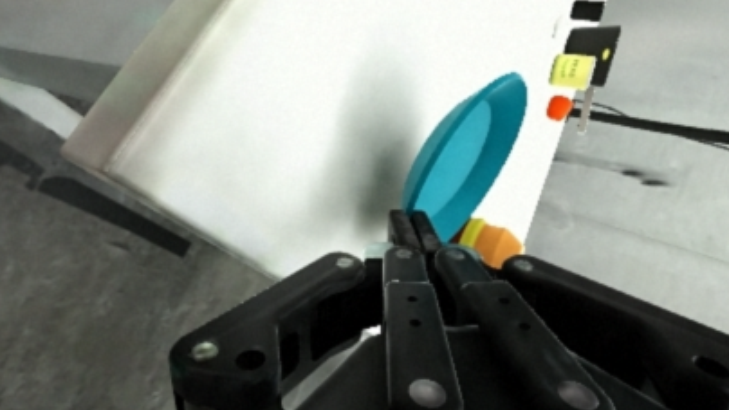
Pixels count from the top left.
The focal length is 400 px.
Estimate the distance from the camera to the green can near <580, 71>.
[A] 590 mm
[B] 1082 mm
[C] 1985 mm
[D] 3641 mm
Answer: [A] 590 mm
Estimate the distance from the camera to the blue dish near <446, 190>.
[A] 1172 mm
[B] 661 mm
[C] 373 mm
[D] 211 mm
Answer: [D] 211 mm
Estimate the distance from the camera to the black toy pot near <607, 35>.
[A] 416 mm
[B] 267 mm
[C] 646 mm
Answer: [C] 646 mm
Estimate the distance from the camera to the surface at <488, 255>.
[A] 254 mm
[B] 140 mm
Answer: [A] 254 mm
